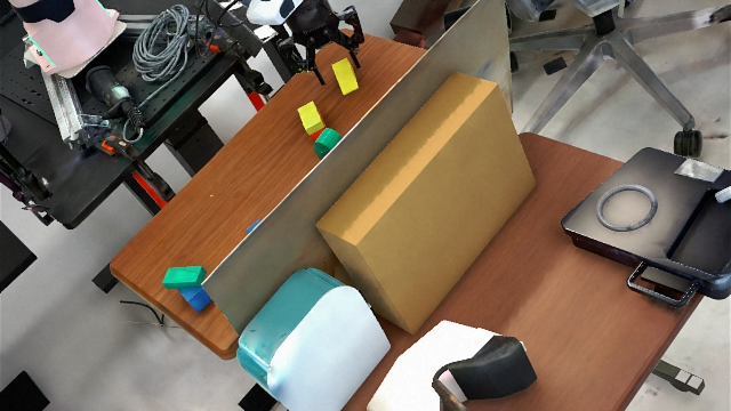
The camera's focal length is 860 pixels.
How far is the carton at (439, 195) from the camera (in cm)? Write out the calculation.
Physical size ≈ 32.7 cm
Endpoints: (357, 287), (511, 117)
Apparent size = √((511 - 357)² + (287 - 117)²) = 229 px
Depth = focal length · physical size / apparent size = 860 · 32.7 / 229 = 122.8 cm
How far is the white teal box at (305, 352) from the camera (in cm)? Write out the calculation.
Physical size ≈ 17.6 cm
Endpoints: (271, 394), (357, 291)
Apparent size = √((357 - 271)² + (394 - 291)²) = 134 px
Depth = focal length · physical size / apparent size = 860 · 17.6 / 134 = 113.0 cm
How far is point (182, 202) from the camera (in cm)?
141.9
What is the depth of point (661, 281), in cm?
109.8
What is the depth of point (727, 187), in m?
1.135
